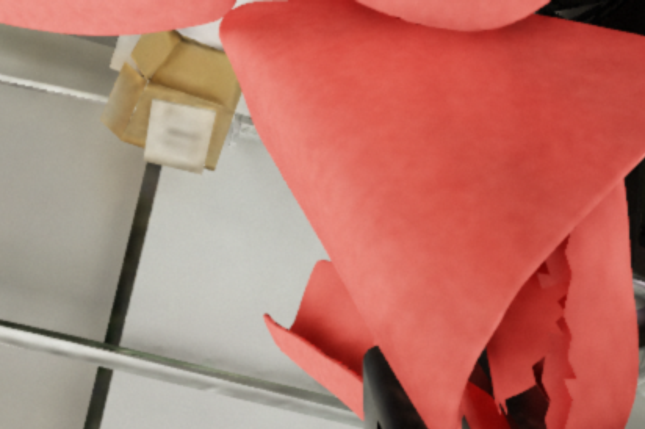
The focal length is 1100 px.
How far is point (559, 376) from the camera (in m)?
0.130
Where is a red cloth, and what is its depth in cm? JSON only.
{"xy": [454, 116], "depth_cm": 13.0}
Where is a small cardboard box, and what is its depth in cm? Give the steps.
Pixel: (166, 126)
Edges: (117, 77), (230, 125)
Span in pixels = √((230 - 117)² + (125 - 77)²) = 123 px
Physical span ≈ 20.8 cm
Depth = focal length · physical span / span in pixels = 1100 · 20.8 / 123 = 186.0 cm
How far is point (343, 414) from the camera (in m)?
2.153
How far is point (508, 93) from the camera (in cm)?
13.3
